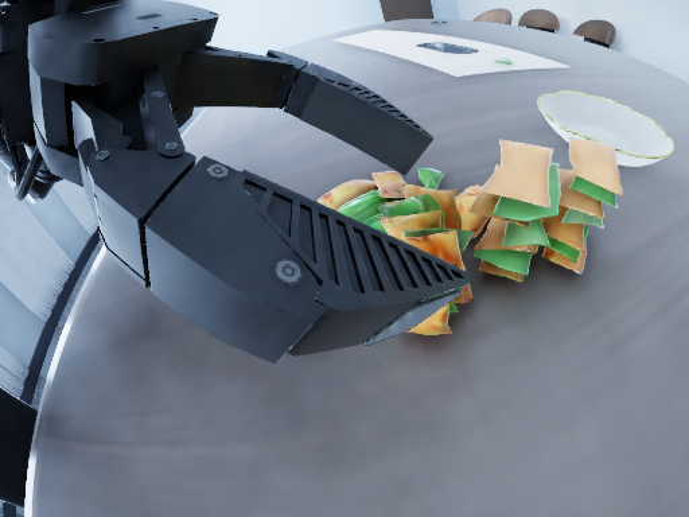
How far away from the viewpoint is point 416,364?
0.432 feet

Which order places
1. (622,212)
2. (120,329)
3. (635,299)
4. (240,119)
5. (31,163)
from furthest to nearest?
1. (240,119)
2. (120,329)
3. (622,212)
4. (635,299)
5. (31,163)

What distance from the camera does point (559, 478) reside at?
7.5cm

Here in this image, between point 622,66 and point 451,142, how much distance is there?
2.416ft

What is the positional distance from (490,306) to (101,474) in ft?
0.87

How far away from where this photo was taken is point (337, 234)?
63mm

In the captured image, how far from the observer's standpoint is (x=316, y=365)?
0.14 m

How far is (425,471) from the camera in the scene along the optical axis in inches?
3.80

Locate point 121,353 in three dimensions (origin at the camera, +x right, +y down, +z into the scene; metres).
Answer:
(-0.177, 0.076, 0.183)

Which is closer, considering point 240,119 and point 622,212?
point 622,212

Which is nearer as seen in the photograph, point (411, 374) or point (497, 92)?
point (411, 374)

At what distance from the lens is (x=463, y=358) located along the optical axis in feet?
0.41

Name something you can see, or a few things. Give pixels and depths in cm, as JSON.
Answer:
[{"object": "grey oblong table insert", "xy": [448, 50], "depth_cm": 69.2}, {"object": "green candy", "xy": [432, 181], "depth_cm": 20.0}, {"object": "bowl", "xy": [569, 113], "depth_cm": 24.5}, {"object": "orange candy", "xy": [389, 183], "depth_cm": 20.6}]

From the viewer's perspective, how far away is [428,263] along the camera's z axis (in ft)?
0.24

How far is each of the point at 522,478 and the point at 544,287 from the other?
99 millimetres

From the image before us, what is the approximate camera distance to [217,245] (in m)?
0.05

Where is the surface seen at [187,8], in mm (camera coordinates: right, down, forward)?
(-69, -109, 85)

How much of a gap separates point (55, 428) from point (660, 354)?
0.43 m
